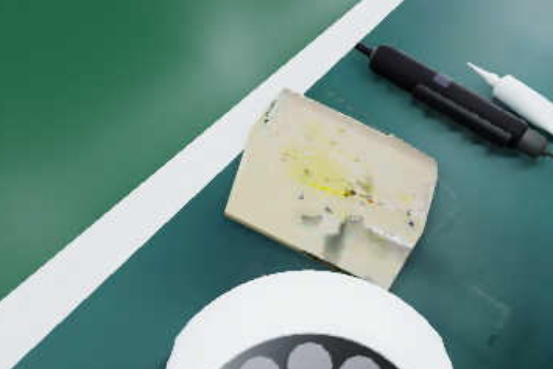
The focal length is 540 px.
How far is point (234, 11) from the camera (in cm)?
62.7
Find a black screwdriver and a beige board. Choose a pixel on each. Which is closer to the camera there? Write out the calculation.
Black screwdriver: at (413, 77), depth ≈ 57.1 cm
Beige board: at (366, 251), depth ≈ 43.2 cm
Depths: 43.2 < 57.1
Closer: beige board
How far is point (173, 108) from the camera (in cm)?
49.9
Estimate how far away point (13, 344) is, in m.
0.331
